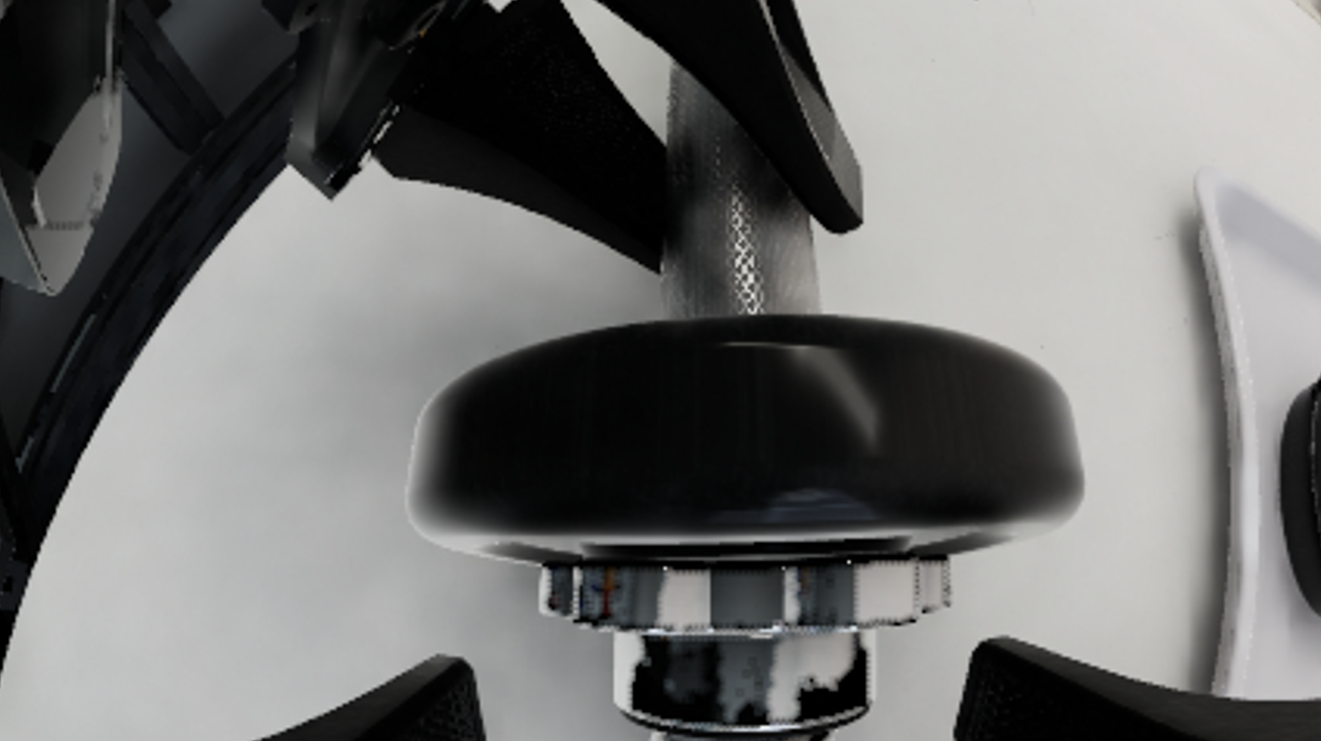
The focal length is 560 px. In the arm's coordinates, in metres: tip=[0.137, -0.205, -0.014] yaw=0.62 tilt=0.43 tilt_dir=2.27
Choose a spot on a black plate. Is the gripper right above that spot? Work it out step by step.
Black plate: pixel (1291, 477)
Spot straight below the gripper: (727, 722)
Offset right in the picture: about 0.199 m
Offset up in the picture: about 0.026 m
Picture right, in the arm's axes = (cos(yaw), sin(yaw)) = (cos(0.62), sin(0.62)) = (0.814, 0.581)
Picture up, in the arm's axes = (-sin(yaw), cos(yaw)) = (-0.581, 0.814)
Move = offset right * picture right + offset up * picture up = 0.199 * (0.814, 0.581) + 0.026 * (-0.581, 0.814) = (0.147, 0.137) m
Target = tip + move = (0.137, -0.205) + (0.147, 0.137) = (0.284, -0.068) m
Length of the move = sqrt(0.147^2 + 0.137^2) = 0.201 m
Lined up (within 0.02 m)? 0.201 >= 0.02, so no
